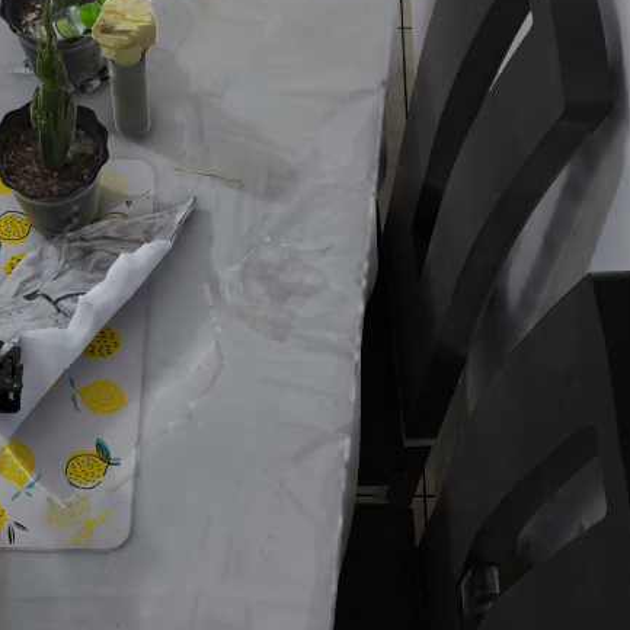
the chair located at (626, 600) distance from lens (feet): 3.2
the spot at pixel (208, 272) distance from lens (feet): 4.7
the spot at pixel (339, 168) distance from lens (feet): 4.9
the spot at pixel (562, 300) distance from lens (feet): 3.7
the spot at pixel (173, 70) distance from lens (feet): 5.1
